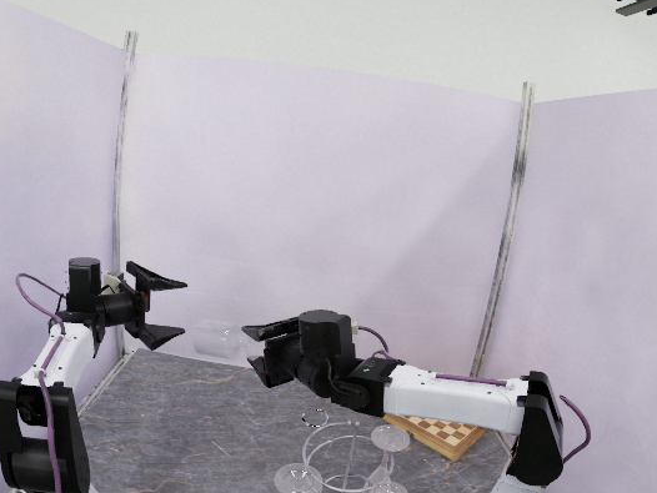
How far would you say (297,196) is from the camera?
1141mm

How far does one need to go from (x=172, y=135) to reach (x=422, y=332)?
3.201ft

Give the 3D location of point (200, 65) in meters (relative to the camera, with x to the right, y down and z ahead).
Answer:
(-0.372, -0.507, 1.036)

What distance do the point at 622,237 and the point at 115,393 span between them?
130.1cm

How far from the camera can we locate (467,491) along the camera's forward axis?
0.79 meters

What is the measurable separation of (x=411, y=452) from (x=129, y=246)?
999 millimetres

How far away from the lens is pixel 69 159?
0.82 metres

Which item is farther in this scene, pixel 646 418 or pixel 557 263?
pixel 557 263

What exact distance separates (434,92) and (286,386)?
96.9cm

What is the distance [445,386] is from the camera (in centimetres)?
47.4

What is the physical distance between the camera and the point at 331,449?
0.92 m

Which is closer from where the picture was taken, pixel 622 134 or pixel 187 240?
pixel 622 134

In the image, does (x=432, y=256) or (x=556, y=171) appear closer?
(x=556, y=171)

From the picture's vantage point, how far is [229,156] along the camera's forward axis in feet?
3.63

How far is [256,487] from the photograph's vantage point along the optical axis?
77.0 cm

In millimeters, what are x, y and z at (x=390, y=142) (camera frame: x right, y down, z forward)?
(175, -292, 1110)

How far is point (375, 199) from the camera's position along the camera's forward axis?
3.772 ft

